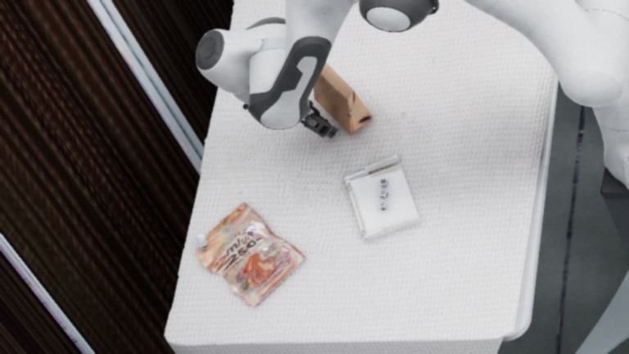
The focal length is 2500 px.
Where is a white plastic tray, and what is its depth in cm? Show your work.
Location: (397, 215)
Edge pixels: (353, 208), (409, 188)
Apparent size = √((409 - 353)² + (208 - 188)²) = 59 px
Real size ≈ 10.0 cm
Distance = focal length × real size / apparent size = 2500 × 10.0 / 59 = 423.7 cm
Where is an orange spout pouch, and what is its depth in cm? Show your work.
Location: (241, 261)
Edge pixels: (225, 280), (270, 230)
Apparent size = √((270 - 225)² + (280 - 230)²) = 67 px
Real size ≈ 11.6 cm
Distance = focal length × real size / apparent size = 2500 × 11.6 / 67 = 432.8 cm
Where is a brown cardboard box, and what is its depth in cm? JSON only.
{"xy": [341, 101], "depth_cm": 428.8}
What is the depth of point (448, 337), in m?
4.041
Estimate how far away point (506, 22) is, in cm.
377.9
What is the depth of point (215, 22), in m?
5.124
